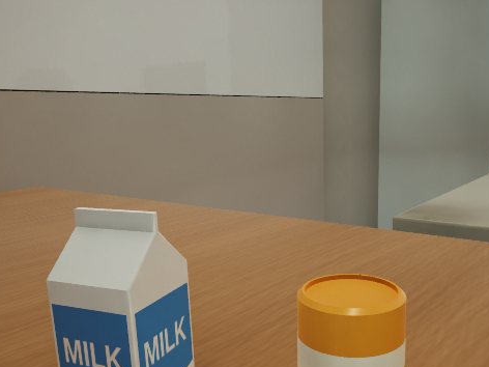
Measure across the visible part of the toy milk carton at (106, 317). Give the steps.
True size ≈ 5.8 cm
Edge pixels: (52, 321), (190, 311)
Size in the image = √((190 - 52)² + (321 - 311)²) = 138 px
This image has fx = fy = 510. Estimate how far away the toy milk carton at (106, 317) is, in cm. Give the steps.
Depth = focal length · true size / size in the image = 510 · 5.8 / 138 = 21.4 cm
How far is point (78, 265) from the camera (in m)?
0.207
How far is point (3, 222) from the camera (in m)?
0.680
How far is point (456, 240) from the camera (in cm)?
52.3
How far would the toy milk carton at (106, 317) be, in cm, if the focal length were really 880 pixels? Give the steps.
Depth = focal length · true size / size in the image = 880 · 5.8 / 138 = 37.0 cm
